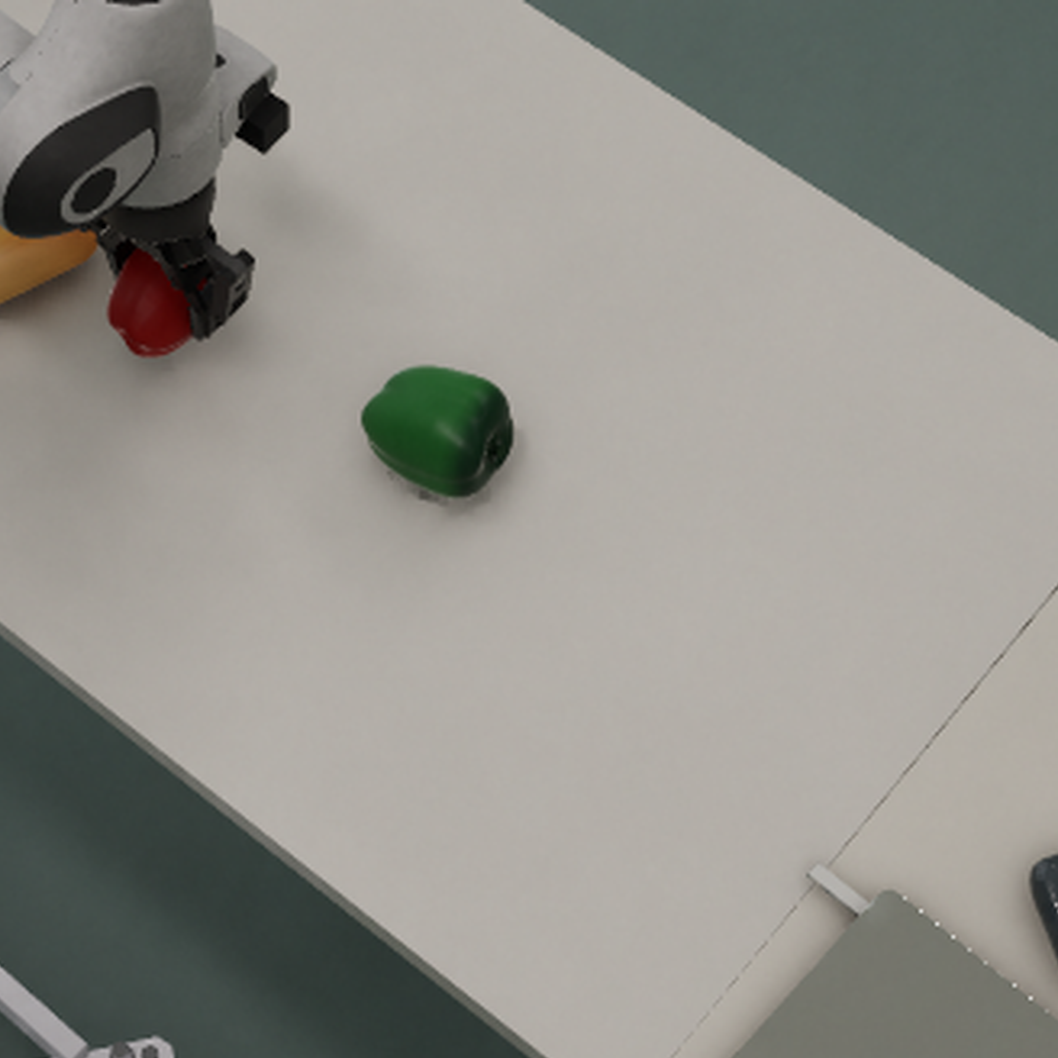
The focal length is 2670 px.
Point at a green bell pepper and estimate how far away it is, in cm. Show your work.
Position in the image: (469, 427)
Edges: (374, 393), (506, 459)
Apparent span = √((506 - 374)² + (459 - 393)²) = 148 px
True span ≈ 9.4 cm
Distance from the camera = focal length × true span / apparent span = 2670 × 9.4 / 148 = 169.6 cm
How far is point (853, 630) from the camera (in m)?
1.68
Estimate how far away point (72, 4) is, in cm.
144.2
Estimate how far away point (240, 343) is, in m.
1.79
